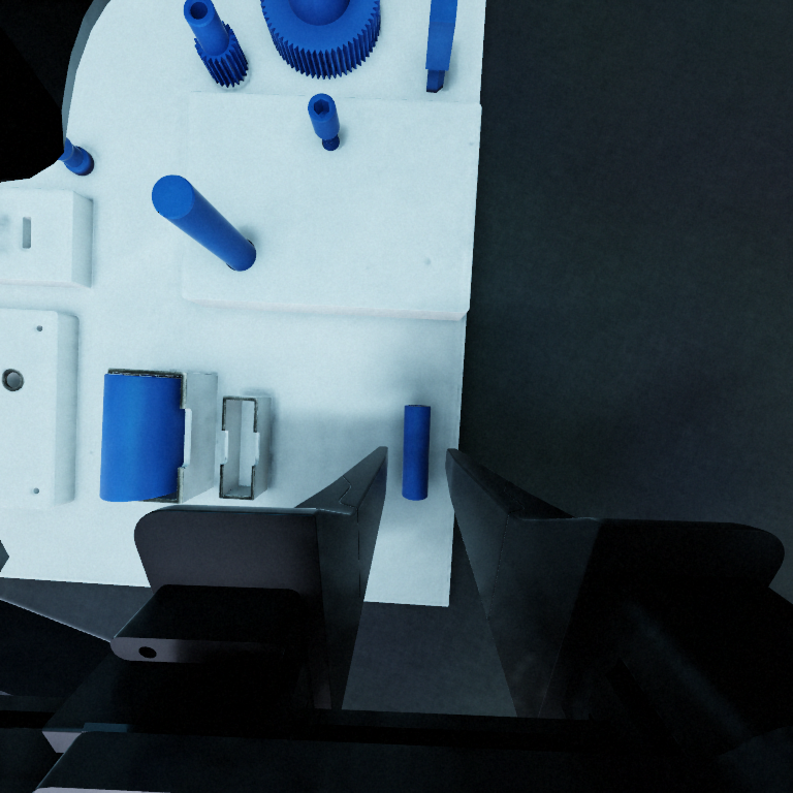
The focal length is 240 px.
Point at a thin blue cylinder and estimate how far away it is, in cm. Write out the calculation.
Pixel: (419, 425)
Edges: (414, 500), (417, 404)
Size in the image = sqrt((417 - 414)^2 + (500 - 404)^2) = 96 px
Actual size: about 5.0 cm
Distance from the camera = focal length * actual size / size in the image = 240 * 5.0 / 96 = 12.5 cm
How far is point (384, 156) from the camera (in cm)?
12.0
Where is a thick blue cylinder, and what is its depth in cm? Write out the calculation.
Pixel: (150, 468)
Edges: (140, 499), (145, 374)
Size in the image = sqrt((145 - 140)^2 + (499 - 374)^2) = 125 px
Actual size: about 5.8 cm
Distance from the camera = focal length * actual size / size in the image = 240 * 5.8 / 125 = 11.1 cm
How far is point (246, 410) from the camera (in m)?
0.138
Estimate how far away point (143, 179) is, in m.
0.136
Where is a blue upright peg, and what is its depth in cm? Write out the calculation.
Pixel: (218, 241)
Edges: (190, 237), (217, 210)
Size in the image = sqrt((217 - 190)^2 + (237 - 210)^2) = 38 px
Actual size: about 1.6 cm
Distance from the camera = focal length * actual size / size in the image = 240 * 1.6 / 38 = 10.1 cm
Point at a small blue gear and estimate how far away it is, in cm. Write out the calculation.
Pixel: (203, 25)
Edges: (197, 49), (234, 32)
Size in the image = sqrt((234 - 197)^2 + (49 - 32)^2) = 41 px
Actual size: about 2.1 cm
Distance from the camera = focal length * actual size / size in the image = 240 * 2.1 / 41 = 12.3 cm
